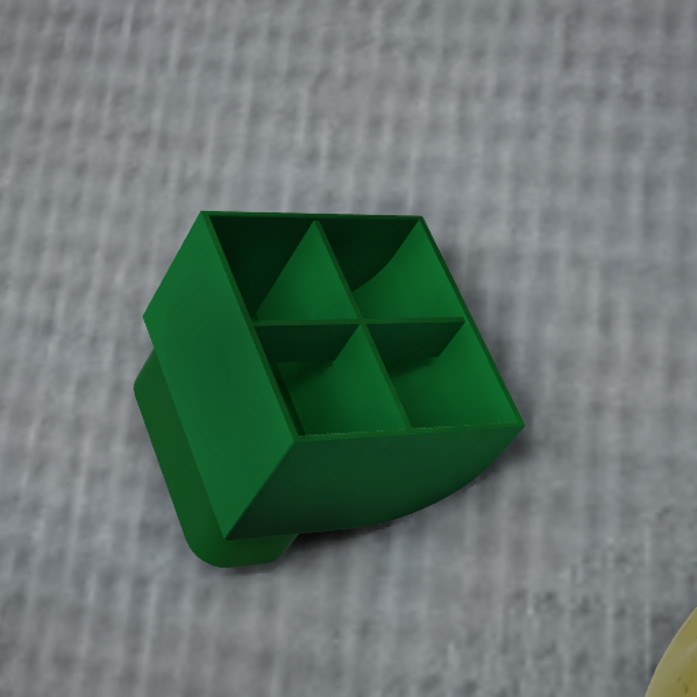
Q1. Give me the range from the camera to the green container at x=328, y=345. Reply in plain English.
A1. Approximately 14.0 in.

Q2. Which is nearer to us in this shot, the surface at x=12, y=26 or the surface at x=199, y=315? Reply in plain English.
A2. The surface at x=199, y=315.

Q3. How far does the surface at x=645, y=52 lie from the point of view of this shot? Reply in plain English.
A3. I'd say 16.0 in.

